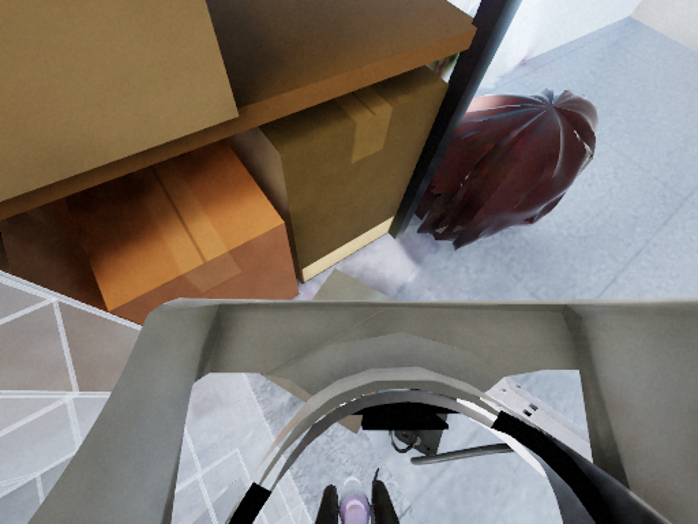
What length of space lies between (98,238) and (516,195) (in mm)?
571

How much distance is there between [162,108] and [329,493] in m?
0.20

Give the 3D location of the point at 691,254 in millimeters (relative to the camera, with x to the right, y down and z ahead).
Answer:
(838, -18, 676)

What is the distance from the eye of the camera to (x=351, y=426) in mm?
417

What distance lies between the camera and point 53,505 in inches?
0.43

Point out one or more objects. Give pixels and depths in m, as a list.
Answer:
- lilac topped pen [351, 505]: 0.076 m

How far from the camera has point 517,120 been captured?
45.0 centimetres

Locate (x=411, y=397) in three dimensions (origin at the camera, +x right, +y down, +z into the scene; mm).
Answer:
(4, 8, 17)

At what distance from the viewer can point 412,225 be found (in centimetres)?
63.7

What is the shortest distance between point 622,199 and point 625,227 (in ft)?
0.31

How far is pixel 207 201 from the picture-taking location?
319mm

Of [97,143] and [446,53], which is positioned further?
[446,53]

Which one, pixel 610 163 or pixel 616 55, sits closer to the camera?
pixel 610 163

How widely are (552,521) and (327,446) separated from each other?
35.9 cm

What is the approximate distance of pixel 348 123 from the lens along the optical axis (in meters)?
0.28

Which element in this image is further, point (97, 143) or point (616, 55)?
point (616, 55)

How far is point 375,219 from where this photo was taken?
1.687 ft

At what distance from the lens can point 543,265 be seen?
623 mm
